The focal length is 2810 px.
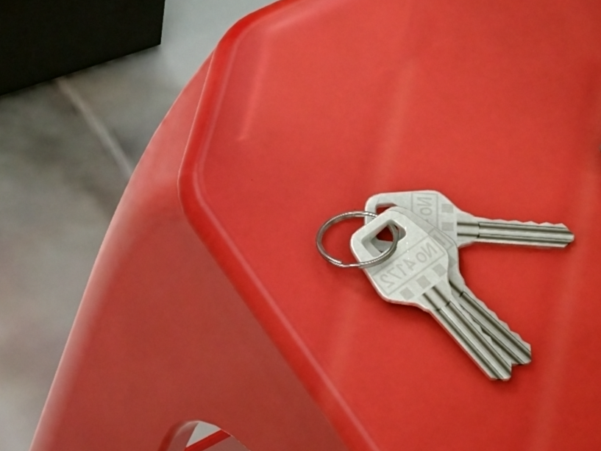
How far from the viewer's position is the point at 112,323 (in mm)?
755

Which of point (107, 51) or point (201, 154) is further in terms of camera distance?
point (107, 51)

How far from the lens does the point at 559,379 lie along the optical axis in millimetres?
664

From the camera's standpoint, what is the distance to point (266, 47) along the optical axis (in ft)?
2.317

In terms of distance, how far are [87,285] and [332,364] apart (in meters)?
0.134

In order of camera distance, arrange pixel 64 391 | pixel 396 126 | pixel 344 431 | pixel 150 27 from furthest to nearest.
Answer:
pixel 150 27
pixel 64 391
pixel 396 126
pixel 344 431

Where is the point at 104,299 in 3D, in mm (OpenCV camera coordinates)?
(-52, 20, 754)

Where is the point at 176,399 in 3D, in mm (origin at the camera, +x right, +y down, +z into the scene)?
(-33, 46, 738)

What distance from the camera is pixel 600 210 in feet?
2.266

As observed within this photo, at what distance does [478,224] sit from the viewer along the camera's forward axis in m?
0.683

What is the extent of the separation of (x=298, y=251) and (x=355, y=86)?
0.168 ft

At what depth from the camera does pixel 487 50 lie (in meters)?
0.713

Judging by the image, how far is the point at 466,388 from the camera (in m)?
0.660

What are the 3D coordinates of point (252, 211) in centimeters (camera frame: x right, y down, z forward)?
(-1.2, -0.3, 68.0)

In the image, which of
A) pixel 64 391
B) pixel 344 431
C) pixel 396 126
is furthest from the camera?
pixel 64 391

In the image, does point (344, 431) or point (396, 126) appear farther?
point (396, 126)

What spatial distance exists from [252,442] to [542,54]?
123 millimetres

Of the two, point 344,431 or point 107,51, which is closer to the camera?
point 344,431

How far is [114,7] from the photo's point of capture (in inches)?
47.41

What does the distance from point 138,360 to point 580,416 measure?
14.1 cm

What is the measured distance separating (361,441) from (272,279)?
1.83 inches

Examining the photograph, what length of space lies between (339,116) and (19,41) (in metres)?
0.515

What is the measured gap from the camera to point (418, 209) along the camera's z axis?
683 mm
